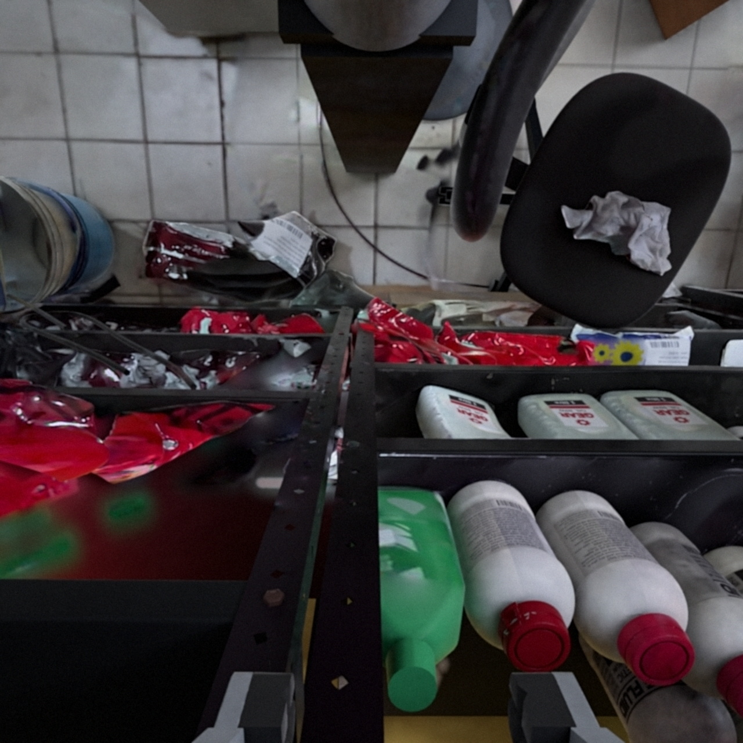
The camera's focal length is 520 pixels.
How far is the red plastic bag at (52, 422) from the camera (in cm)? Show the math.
Physical size ≈ 9.8 cm
Edges: (36, 470), (63, 393)
Apparent size = √((63 - 36)² + (470 - 393)²) = 82 px
Depth = focal length · physical size / apparent size = 520 · 9.8 / 82 = 62.1 cm
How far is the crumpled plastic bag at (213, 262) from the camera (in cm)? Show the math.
Physical size ≈ 50.4 cm
Edges: (142, 244), (306, 287)
Apparent size = √((306 - 142)² + (287 - 244)²) = 170 px
Depth = focal length · physical size / apparent size = 520 · 50.4 / 170 = 154.2 cm
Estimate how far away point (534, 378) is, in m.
0.760
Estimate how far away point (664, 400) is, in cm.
72.4
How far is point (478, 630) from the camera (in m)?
0.363
